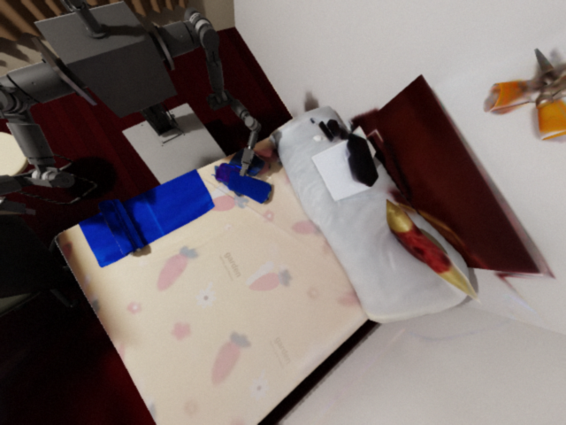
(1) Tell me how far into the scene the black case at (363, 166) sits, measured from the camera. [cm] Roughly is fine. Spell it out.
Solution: One hundred eight centimetres
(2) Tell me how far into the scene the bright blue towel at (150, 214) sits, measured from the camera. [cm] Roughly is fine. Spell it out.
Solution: One hundred three centimetres
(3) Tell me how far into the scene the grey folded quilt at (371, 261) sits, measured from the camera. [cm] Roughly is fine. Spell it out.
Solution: One hundred ten centimetres
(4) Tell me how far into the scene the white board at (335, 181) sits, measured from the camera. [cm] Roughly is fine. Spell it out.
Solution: One hundred eleven centimetres
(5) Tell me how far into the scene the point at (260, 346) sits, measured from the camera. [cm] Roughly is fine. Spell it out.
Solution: One hundred five centimetres
